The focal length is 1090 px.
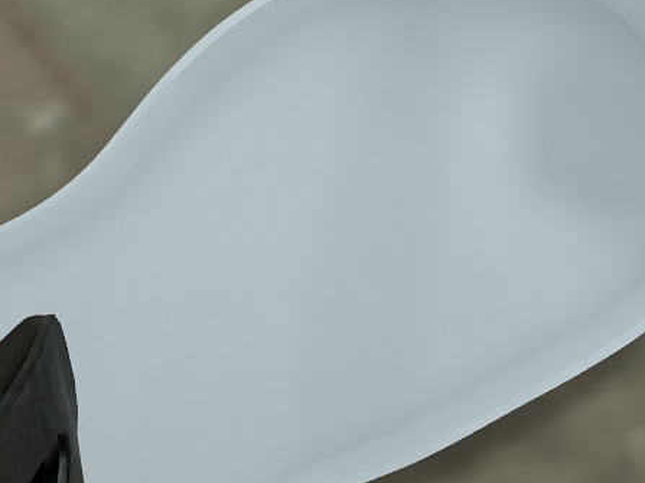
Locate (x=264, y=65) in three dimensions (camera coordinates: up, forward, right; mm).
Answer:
(38, 234, -12)

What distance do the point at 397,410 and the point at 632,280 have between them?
55 millimetres

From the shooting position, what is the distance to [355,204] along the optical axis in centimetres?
23.0

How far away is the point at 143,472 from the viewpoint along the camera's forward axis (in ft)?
0.78

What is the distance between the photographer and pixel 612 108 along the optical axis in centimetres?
22.8

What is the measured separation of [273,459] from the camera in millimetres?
231

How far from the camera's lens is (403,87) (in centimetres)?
22.9

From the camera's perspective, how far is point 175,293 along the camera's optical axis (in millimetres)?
236

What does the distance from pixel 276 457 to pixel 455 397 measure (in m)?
0.04

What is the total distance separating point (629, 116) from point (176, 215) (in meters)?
0.10

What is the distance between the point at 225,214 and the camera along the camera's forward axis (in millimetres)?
234

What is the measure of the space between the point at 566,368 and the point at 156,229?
0.09m

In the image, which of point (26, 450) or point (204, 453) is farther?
point (204, 453)

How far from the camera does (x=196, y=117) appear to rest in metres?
0.24

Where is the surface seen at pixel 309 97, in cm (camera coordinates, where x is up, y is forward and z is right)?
(3.1, 23.2, -0.3)

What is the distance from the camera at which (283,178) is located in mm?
232

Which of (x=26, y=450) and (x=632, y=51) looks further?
(x=632, y=51)

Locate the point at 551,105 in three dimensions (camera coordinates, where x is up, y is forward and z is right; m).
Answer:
(0.028, 0.228, 0.048)

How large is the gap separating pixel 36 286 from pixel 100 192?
0.085ft

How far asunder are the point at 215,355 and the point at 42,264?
4.4 cm

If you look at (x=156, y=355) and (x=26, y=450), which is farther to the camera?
(x=156, y=355)
